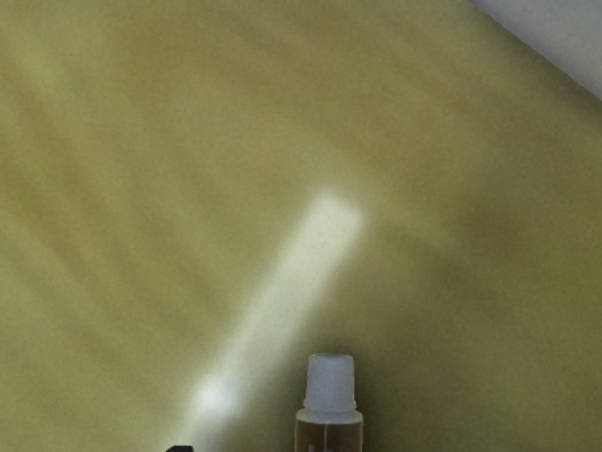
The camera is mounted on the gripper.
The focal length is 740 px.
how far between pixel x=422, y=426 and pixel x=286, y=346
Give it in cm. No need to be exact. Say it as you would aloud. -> three centimetres
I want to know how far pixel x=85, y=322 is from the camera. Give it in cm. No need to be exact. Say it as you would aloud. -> fifteen centimetres
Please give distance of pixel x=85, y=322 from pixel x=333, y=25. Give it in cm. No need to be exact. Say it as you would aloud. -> eight centimetres
